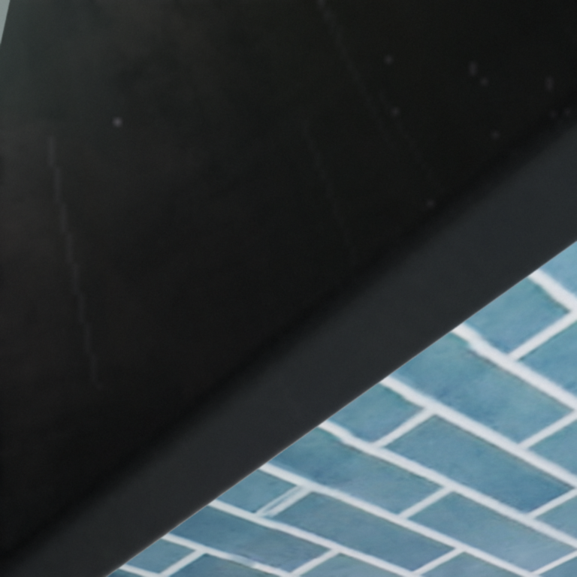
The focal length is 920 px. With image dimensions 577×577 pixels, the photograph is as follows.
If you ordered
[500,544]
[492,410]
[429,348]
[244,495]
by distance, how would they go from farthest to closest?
[500,544], [244,495], [492,410], [429,348]

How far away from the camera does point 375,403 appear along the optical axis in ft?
1.36

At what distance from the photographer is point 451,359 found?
39.7 centimetres

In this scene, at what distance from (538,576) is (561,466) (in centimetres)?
12.9

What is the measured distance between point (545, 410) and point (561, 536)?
135 mm

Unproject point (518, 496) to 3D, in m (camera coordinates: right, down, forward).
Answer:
(0.122, 0.111, 0.491)

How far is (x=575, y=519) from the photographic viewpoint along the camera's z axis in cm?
51.6

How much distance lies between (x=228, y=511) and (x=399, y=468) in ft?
0.30

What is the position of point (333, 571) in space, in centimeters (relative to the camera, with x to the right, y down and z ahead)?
(2.6, 16.5, 53.6)

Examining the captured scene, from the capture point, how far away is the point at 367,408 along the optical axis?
41.8 centimetres

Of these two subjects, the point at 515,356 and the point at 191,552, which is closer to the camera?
the point at 515,356

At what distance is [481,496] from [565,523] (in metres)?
0.07

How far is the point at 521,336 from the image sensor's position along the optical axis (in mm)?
390

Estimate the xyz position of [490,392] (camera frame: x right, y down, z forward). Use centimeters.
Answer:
(9.2, 4.7, 41.8)

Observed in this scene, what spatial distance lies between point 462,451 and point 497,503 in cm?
6.2

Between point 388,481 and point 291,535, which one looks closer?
point 388,481

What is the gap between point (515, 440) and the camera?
0.45 metres

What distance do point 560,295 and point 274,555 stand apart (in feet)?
0.78

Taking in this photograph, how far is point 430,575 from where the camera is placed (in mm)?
552

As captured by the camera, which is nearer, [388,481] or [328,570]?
[388,481]

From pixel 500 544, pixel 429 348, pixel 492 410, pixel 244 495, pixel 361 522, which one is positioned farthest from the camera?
pixel 500 544

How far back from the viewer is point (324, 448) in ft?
1.44

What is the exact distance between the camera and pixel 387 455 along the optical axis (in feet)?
1.47
